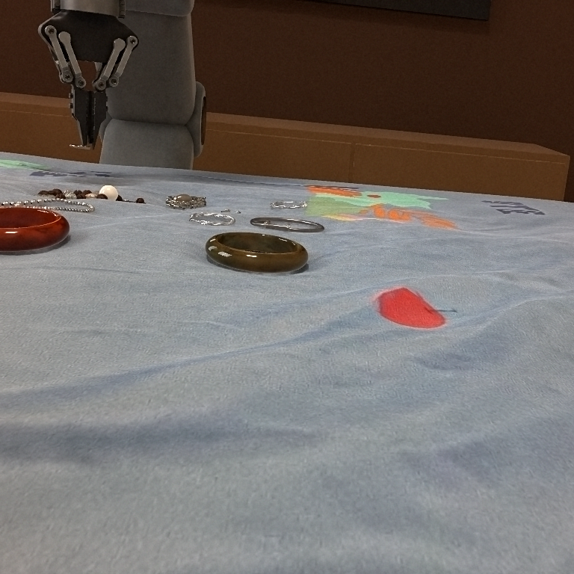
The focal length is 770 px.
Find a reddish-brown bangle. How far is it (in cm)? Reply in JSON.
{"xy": [42, 223], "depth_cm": 59.9}
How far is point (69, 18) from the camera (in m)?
0.76
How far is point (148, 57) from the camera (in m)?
1.32
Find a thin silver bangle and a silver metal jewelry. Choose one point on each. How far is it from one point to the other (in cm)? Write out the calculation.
Thin silver bangle: at (270, 226), depth ~ 70.0 cm
Silver metal jewelry: at (178, 199), depth ~ 80.7 cm
Offset in the image plane ~ 11.8 cm
Depth offset = 80.7 - 70.0 = 10.7 cm
Total distance = sqrt(offset in the image plane**2 + depth offset**2) = sqrt(11.8**2 + 10.7**2) = 15.9 cm
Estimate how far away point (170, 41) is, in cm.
129.4
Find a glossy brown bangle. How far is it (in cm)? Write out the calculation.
Position in the image: (283, 251)
Edges: (205, 246), (307, 258)
Apparent span = sqrt((307 - 205)**2 + (258 - 246)**2) = 103 px
True span ~ 7.5 cm
Depth = focal length * true span / apparent span = 770 * 7.5 / 103 = 56.1 cm
